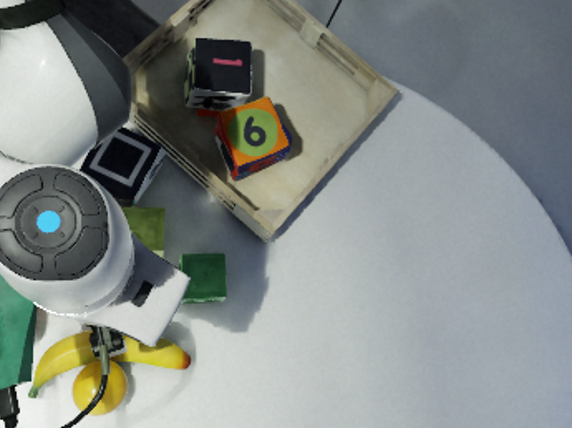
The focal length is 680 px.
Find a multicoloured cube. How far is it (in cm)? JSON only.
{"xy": [262, 131], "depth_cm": 85.8}
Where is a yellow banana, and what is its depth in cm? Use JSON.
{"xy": [65, 349], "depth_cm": 77.1}
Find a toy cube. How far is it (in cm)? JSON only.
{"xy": [222, 67], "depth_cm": 87.4}
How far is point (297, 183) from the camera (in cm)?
93.0
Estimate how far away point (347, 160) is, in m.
0.96
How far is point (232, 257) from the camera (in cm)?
88.2
